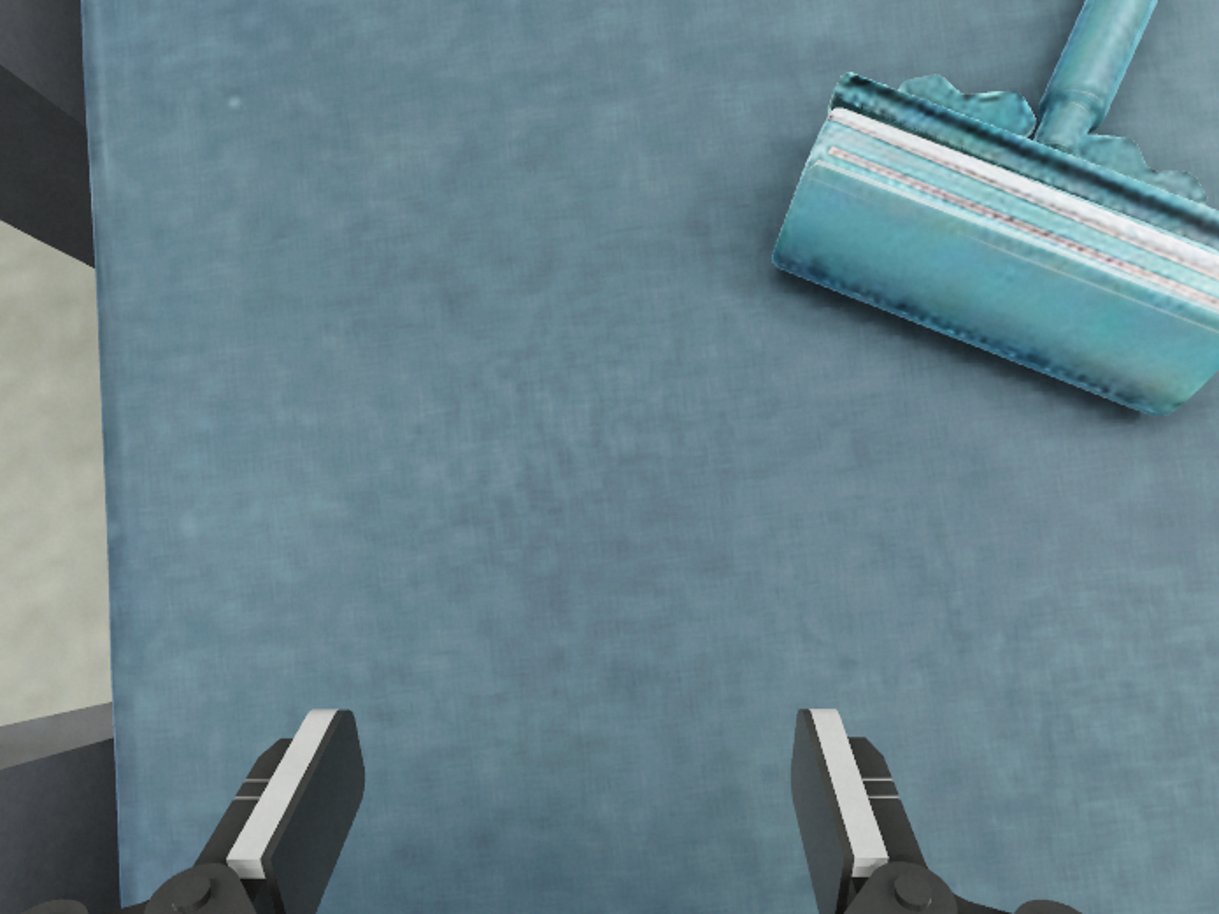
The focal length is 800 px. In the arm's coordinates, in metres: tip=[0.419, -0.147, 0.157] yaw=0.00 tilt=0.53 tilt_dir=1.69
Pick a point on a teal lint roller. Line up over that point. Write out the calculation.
Teal lint roller: pixel (1021, 288)
Spot straight below the gripper: (637, 646)
Offset right in the picture ≈ 0.143 m
Offset up in the picture ≈ 0.135 m
Picture right, in the arm's axes = (cos(yaw), sin(yaw)) = (cos(0.00), sin(0.00)) = (1.000, 0.000)
Picture up, in the arm's axes = (-sin(yaw), cos(yaw)) = (0.000, 1.000)
Move = offset right × picture right + offset up × picture up = 0.143 × (1.000, 0.000) + 0.135 × (0.000, 1.000) = (0.143, 0.135) m
Goal = tip + move = (0.419, -0.147) + (0.143, 0.135) = (0.562, -0.012) m
Length of the move = √(0.143² + 0.135²) = 0.197 m
Lined up already (within 0.02 m)? 0.197 ≥ 0.02, so no
